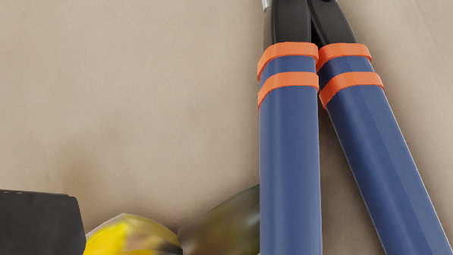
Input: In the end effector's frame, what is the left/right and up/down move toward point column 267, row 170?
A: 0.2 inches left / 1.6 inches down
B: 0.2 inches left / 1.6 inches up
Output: A
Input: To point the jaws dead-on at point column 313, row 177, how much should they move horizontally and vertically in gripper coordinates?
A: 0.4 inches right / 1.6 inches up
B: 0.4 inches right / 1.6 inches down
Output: B
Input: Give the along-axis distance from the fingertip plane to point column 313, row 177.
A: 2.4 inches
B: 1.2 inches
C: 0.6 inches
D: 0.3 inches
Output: A
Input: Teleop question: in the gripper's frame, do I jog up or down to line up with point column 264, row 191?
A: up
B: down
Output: B
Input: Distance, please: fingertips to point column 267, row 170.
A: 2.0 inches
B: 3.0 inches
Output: B
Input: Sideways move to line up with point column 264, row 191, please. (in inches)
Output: 0.2 inches left.
